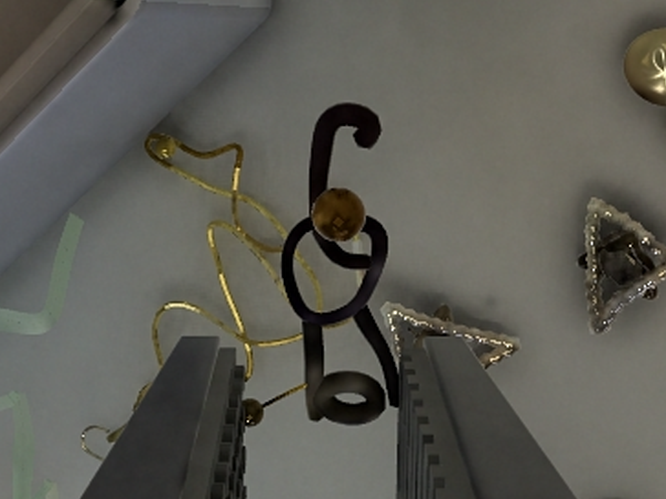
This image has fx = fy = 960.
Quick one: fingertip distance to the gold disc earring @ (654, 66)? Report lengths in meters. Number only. 0.102
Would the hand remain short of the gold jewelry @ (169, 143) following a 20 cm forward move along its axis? no
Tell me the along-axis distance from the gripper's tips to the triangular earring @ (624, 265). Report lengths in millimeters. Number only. 68
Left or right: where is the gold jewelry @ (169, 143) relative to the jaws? left
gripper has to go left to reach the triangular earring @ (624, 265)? no
